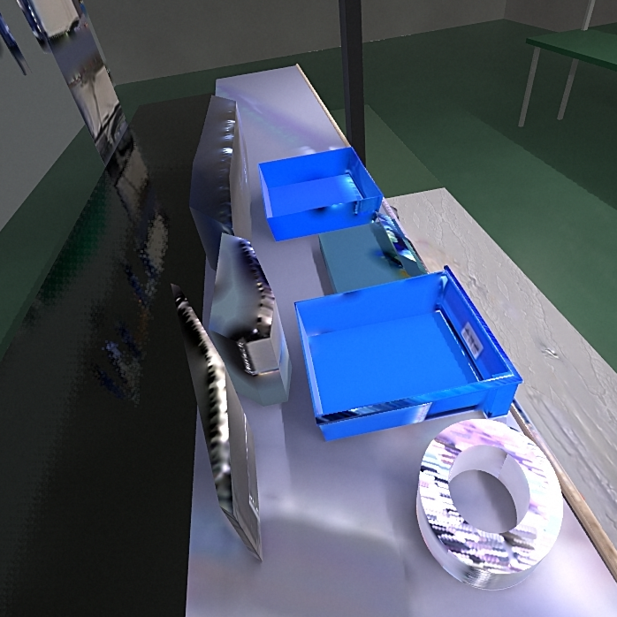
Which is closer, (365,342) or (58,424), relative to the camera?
(365,342)

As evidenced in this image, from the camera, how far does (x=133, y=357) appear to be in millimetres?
1258

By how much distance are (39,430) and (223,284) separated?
0.871 metres

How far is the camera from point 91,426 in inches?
42.93

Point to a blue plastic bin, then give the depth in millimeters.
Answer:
(445, 358), 608 millimeters

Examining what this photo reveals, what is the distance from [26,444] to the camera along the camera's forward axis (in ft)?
3.524

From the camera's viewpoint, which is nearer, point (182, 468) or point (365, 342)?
point (365, 342)

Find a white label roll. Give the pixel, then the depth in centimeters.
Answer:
(441, 528), 39.4 centimeters

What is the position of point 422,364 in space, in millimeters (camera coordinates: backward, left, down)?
(-605, -166, 82)

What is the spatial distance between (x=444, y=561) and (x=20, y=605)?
856 millimetres

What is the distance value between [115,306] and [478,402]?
1.298 m

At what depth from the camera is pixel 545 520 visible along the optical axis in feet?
1.271

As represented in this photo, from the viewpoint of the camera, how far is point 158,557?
838 mm

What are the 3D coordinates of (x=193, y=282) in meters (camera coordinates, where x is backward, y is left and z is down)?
(-1.503, 0.422, -0.096)

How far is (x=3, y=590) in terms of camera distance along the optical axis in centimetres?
82.9

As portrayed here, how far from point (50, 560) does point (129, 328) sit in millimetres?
678

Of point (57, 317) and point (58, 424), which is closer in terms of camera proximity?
point (58, 424)

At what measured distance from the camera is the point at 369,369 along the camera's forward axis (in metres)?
0.610

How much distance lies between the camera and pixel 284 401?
0.588 meters
